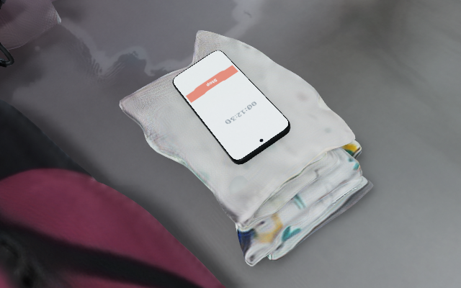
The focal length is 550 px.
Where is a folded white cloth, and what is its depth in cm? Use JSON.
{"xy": [282, 159], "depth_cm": 53.7}
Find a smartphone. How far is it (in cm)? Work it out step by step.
Location: (240, 99)
Opposite edges: (204, 125), (255, 86)
Apparent span = √((255 − 204)² + (125 − 86)²) = 64 px
Actual span ≈ 7.0 cm
Depth = focal length × actual span ÷ apparent span = 550 × 7.0 ÷ 64 = 60.2 cm
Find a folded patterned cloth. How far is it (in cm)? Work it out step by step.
Location: (269, 230)
Opposite edges: (240, 247), (355, 159)
Apparent span = √((355 − 240)² + (247 − 159)²) = 145 px
Actual span ≈ 14.3 cm
Depth = focal length × actual span ÷ apparent span = 550 × 14.3 ÷ 145 = 54.2 cm
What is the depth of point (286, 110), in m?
0.56
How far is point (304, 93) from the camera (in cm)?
57.7
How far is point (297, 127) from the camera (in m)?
0.55
